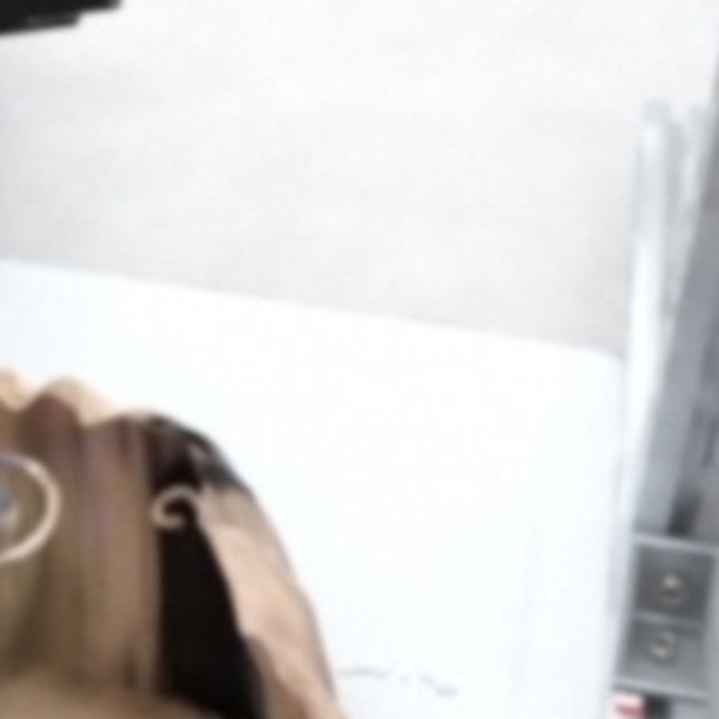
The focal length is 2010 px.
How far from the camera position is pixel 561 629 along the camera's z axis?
25.92 inches

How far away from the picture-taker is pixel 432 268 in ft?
2.685

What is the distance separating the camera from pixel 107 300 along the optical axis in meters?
0.776

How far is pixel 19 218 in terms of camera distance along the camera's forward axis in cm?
82.5

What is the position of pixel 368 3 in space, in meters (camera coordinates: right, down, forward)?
(0.005, -0.176, 0.989)

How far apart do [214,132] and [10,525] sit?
43.1 centimetres

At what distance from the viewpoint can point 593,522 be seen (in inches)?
27.52

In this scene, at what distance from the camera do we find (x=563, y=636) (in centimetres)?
65.6

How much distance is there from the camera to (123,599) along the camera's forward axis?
598mm

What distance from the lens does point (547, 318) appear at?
0.798 metres

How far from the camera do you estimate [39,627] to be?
623mm

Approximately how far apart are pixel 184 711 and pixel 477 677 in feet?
0.307

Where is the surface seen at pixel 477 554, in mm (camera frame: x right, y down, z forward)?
(40, 66, 682)

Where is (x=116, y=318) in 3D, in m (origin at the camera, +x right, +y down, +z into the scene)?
(-0.093, -0.016, 0.768)

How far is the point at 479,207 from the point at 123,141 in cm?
15.9
